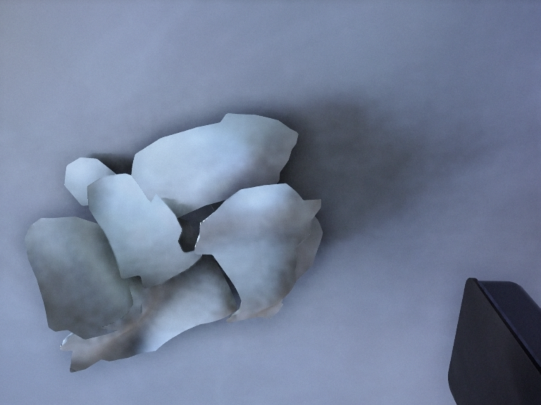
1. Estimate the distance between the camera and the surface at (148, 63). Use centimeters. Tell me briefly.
Estimated at 8.0cm.
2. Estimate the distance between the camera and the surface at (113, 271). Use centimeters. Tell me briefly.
Estimated at 7.1cm.
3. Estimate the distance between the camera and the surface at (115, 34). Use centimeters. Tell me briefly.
Estimated at 7.8cm.
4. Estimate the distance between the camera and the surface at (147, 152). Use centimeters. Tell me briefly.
Estimated at 7.2cm.
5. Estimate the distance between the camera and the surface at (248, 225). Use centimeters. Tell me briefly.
Estimated at 6.0cm.
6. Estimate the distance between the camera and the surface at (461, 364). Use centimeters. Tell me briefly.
Estimated at 7.2cm.
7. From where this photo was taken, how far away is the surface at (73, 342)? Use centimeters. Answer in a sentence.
The surface at (73, 342) sits about 7.7cm away.
